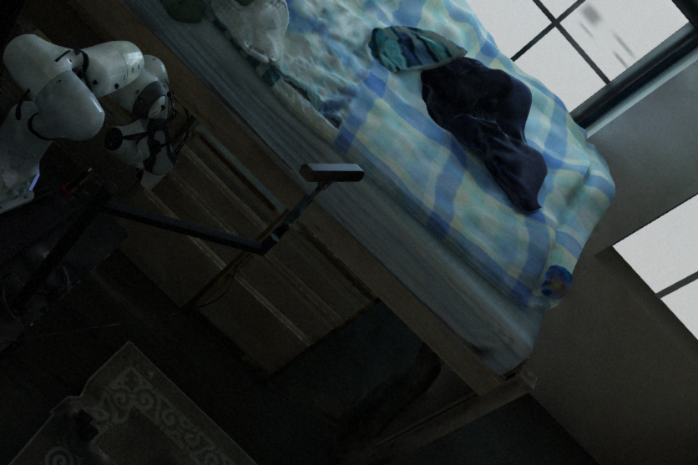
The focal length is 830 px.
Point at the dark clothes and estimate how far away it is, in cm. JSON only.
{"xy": [488, 98], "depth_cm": 278.4}
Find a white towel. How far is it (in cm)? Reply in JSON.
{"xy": [265, 23], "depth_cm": 232.0}
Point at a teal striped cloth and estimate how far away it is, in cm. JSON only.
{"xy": [391, 54], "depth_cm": 272.4}
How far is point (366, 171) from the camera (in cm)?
240.8
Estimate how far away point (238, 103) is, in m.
2.378
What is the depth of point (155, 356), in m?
3.007
